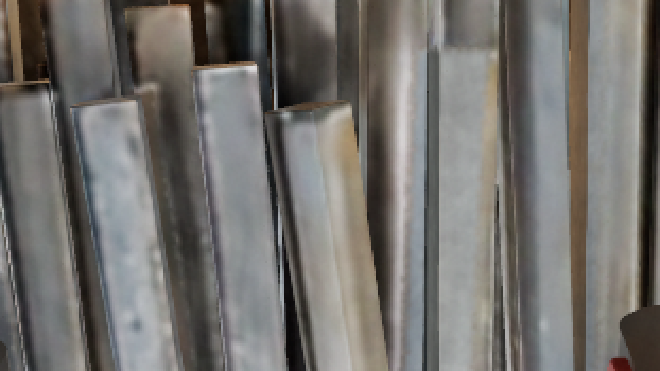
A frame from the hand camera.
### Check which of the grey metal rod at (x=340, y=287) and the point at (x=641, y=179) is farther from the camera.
The point at (x=641, y=179)

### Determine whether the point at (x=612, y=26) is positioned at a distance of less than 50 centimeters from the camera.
Yes

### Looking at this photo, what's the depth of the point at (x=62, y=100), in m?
0.186 meters

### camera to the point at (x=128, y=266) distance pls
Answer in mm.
180 millimeters

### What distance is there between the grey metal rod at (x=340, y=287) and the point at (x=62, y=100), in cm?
6.0 centimeters

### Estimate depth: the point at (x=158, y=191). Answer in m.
0.190 meters

